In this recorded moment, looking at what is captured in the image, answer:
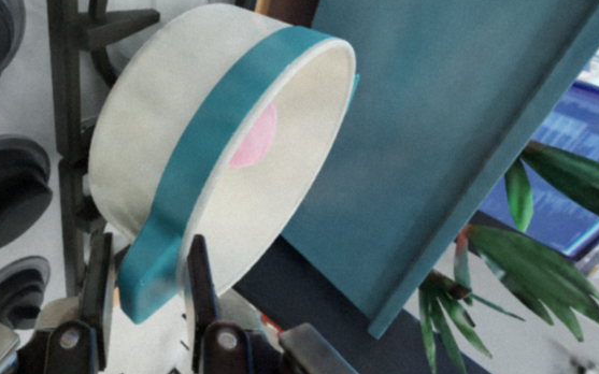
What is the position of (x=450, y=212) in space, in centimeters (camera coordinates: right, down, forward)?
(6.9, 0.8, 27.5)

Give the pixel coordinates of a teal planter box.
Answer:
[466, 47]

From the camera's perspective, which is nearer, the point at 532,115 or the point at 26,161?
the point at 26,161

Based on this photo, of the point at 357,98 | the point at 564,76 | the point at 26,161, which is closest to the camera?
the point at 26,161

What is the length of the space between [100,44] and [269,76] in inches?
2.54

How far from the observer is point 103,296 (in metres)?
0.119

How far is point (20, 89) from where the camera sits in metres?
0.137

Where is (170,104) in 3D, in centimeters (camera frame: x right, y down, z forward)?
(-4.3, -2.7, 13.4)

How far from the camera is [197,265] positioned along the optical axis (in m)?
0.138

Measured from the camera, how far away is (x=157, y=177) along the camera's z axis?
0.136 m

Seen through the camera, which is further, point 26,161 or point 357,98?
point 357,98

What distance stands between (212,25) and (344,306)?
0.283 metres

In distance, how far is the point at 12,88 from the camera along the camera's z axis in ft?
0.436

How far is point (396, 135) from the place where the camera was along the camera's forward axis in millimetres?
273

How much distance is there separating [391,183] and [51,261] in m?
0.205

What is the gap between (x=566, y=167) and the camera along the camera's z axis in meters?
0.255

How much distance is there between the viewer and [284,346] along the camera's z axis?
11.7cm

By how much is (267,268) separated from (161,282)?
244mm
